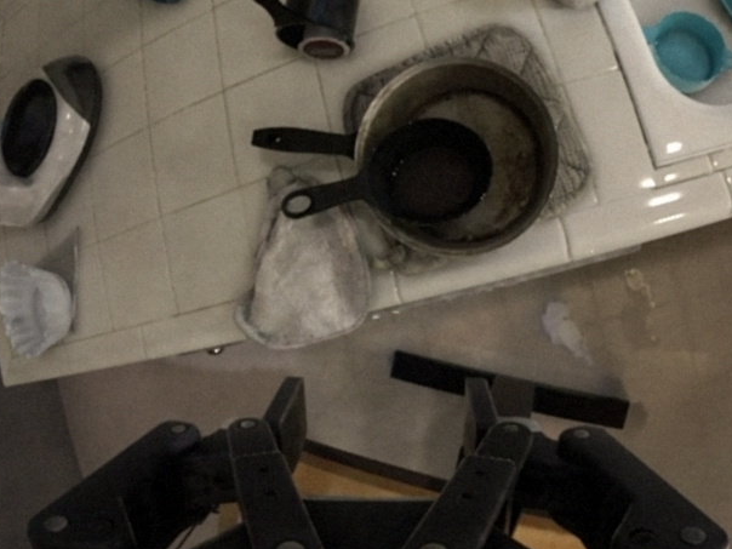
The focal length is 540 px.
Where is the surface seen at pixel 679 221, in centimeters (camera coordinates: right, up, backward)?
(26.6, 4.3, -40.0)

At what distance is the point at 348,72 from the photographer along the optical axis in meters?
0.50

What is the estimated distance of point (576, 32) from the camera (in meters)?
0.43

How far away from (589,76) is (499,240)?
0.18m

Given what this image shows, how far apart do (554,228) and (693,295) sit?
998 mm

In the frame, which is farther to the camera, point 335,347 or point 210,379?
point 210,379

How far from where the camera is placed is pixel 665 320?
1205 mm

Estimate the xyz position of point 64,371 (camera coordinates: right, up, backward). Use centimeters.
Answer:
(-40.9, -13.5, -64.3)

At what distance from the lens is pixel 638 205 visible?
1.359 feet

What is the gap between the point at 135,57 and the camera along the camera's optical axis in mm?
596

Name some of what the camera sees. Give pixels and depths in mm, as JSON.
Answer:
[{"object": "white paper filter", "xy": [34, 325], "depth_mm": 656}, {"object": "black utensil", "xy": [427, 166], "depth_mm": 458}, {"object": "coffee maker", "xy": [26, 153], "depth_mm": 596}, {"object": "grey cloth", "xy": [292, 276], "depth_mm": 496}]

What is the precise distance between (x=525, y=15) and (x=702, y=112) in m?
0.19

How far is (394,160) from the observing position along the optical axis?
0.46 metres

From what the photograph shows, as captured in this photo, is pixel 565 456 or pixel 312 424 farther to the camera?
pixel 312 424

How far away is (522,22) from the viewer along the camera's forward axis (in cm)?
44.2

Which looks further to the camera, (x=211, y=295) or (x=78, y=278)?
(x=78, y=278)

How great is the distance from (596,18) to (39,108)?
2.173 feet

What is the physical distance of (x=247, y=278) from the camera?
0.54 metres
